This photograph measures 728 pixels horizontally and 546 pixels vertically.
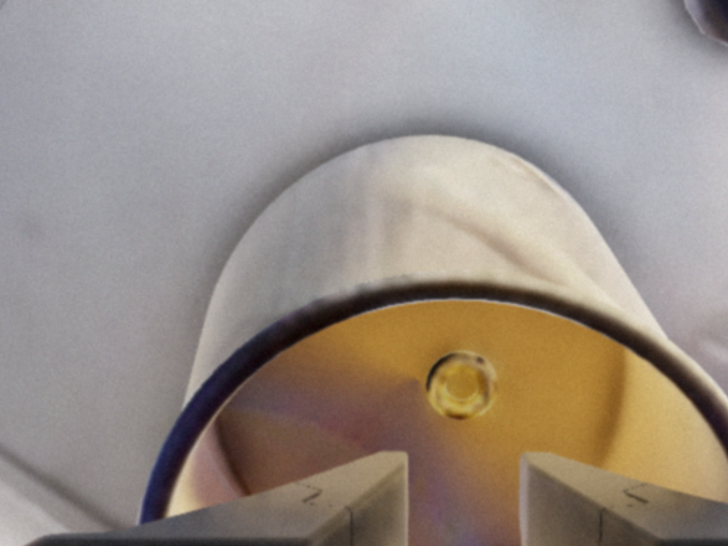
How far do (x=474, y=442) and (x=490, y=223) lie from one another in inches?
2.67

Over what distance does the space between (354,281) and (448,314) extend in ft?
0.218

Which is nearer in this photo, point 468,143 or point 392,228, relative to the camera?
point 392,228

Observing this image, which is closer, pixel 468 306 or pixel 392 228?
pixel 392 228

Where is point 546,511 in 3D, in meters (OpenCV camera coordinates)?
(0.023, 0.030, 0.160)

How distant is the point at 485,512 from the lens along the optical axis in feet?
0.784

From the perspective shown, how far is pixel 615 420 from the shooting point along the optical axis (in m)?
0.231

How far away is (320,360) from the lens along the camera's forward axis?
0.232 meters

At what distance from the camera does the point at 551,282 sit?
0.532 feet

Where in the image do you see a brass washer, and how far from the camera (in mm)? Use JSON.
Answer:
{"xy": [441, 372], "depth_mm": 229}

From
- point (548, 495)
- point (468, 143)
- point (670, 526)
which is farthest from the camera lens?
point (468, 143)

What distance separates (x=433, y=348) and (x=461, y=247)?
0.209 feet

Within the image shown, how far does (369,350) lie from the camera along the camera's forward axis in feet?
0.758

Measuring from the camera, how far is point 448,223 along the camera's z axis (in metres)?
0.178

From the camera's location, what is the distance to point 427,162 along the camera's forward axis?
8.09 inches

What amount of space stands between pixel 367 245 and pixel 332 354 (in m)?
0.060

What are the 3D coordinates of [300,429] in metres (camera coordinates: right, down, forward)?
(-0.012, 0.029, 0.236)

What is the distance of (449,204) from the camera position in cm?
18.5
